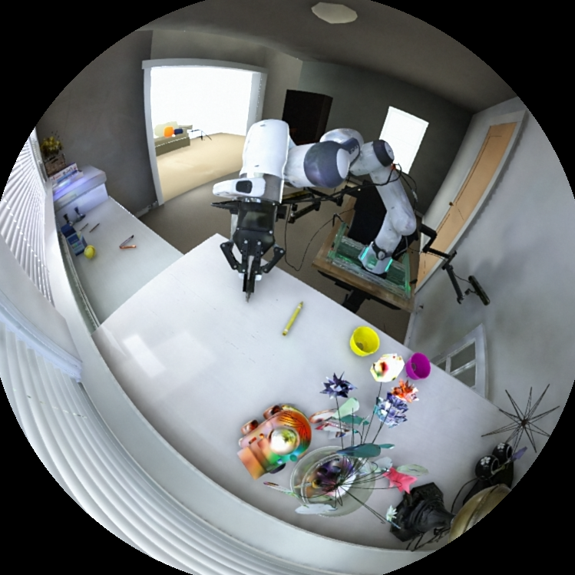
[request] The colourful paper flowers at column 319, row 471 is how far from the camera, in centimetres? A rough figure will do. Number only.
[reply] 22
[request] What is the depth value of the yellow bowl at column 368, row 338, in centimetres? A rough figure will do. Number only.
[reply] 40
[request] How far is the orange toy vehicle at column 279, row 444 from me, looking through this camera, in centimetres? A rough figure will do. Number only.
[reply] 22
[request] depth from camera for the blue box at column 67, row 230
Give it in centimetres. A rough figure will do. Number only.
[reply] 56
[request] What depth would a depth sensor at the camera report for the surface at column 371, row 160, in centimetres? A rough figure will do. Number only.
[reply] 57
